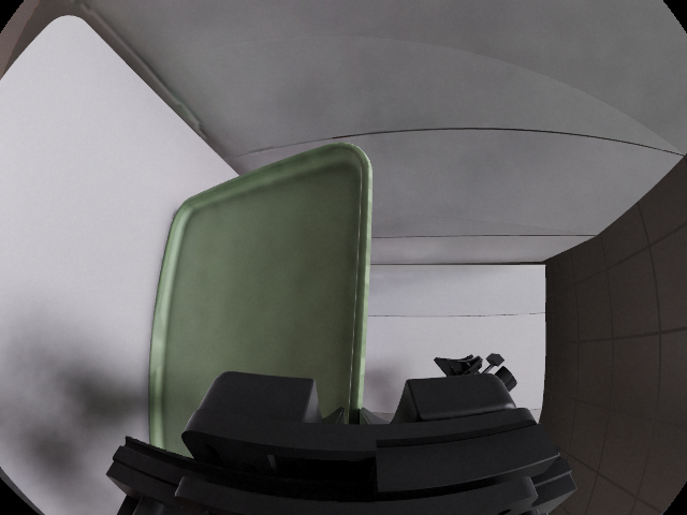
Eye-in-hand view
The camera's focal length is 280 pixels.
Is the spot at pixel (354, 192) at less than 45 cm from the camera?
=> Yes.
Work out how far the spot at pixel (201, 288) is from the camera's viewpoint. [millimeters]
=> 253 mm.
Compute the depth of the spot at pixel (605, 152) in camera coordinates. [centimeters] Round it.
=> 30 cm.
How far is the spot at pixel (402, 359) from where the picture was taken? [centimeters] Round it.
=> 105 cm.
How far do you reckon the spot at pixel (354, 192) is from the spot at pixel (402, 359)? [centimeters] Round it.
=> 99 cm.
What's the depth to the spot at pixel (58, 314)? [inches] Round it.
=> 6 in.
